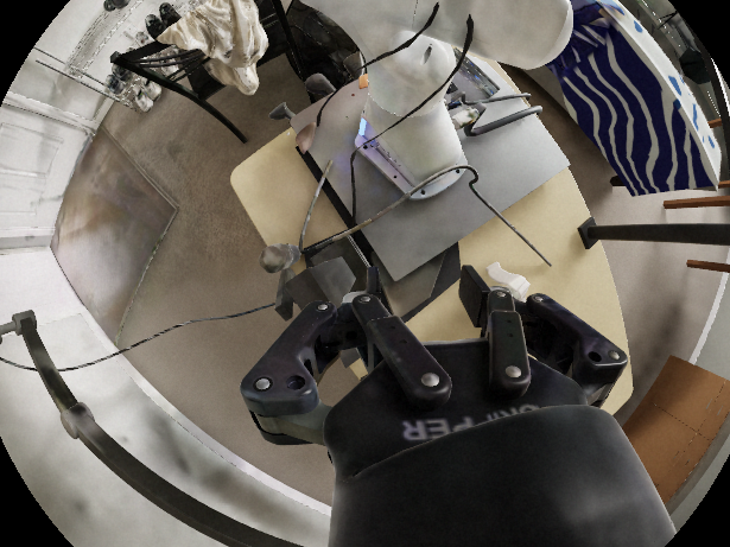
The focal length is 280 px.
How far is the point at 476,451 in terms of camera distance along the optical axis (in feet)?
0.109

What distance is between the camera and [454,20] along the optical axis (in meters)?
0.138

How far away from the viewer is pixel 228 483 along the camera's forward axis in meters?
1.204

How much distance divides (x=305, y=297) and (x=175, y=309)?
1.536 m

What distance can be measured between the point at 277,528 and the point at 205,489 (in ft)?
1.561

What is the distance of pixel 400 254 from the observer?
19.77 inches

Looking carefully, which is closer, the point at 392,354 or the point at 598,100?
the point at 392,354

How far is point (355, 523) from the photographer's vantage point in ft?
0.109

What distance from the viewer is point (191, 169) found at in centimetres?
124.3

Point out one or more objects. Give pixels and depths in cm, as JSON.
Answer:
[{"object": "beige cloth", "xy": [245, 37], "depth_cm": 46.4}, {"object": "blue white striped furnishing", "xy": [630, 102], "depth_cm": 57.7}, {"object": "black chair", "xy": [204, 81], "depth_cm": 74.8}]

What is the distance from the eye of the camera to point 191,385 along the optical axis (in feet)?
4.544

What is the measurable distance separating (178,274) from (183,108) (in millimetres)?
989

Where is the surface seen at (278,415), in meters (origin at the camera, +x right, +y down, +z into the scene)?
(-0.027, 0.043, 0.075)

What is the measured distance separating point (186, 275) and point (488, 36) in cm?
159.2

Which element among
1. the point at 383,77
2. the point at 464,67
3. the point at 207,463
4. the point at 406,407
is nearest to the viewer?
the point at 406,407

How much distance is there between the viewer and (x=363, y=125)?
40.7cm

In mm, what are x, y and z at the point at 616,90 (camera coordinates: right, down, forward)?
(984, -717, 595)
